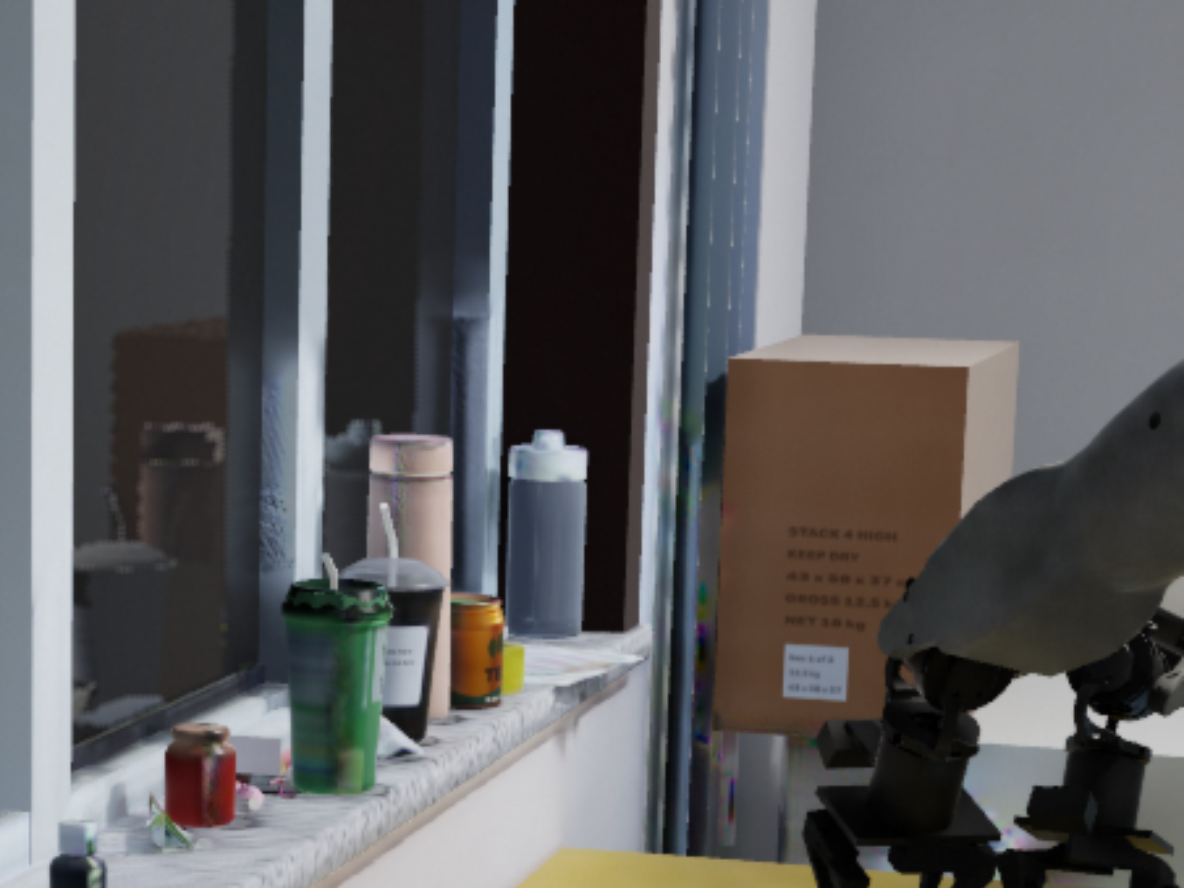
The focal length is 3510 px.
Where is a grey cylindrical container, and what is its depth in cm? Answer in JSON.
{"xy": [540, 603], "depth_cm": 325.2}
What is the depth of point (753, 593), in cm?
349.1
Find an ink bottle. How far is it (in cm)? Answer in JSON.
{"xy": [69, 884], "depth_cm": 210.0}
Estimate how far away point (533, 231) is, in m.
3.264
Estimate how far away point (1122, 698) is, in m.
2.544
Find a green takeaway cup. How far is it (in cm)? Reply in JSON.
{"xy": [323, 721], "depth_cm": 247.3}
